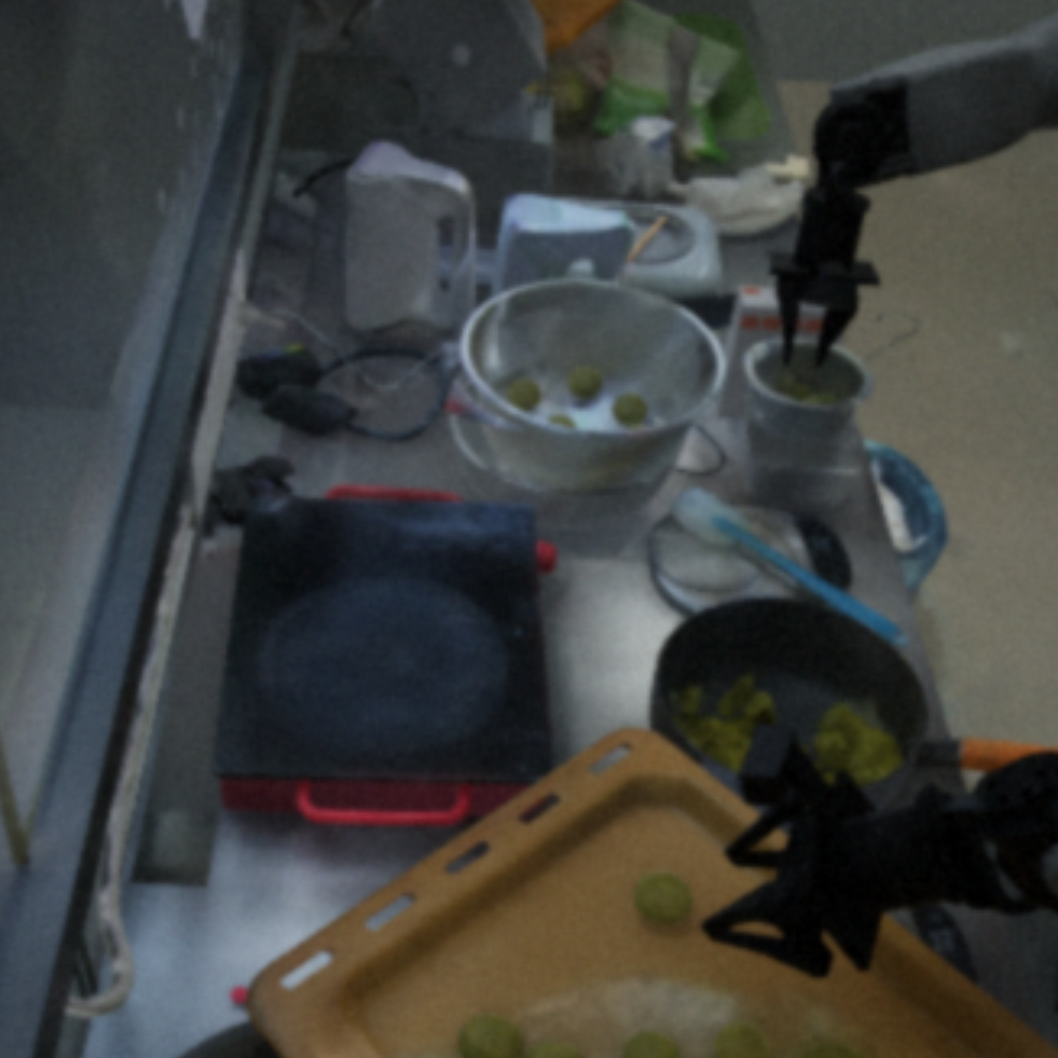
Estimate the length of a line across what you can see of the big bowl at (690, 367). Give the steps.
Real span: about 23.9 cm
Opposite edges: (459, 342), (695, 421)
Span in pixels = sqrt((695 - 459)^2 + (421 - 342)^2) = 249 px
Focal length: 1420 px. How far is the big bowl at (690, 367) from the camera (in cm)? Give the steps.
Distance = focal length * real span / span in pixels = 1420 * 23.9 / 249 = 136.3 cm
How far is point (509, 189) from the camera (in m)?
1.662
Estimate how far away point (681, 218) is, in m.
1.795
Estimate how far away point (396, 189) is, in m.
1.545
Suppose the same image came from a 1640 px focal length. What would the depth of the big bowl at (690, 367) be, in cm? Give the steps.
Distance = focal length * real span / span in pixels = 1640 * 23.9 / 249 = 157.4 cm
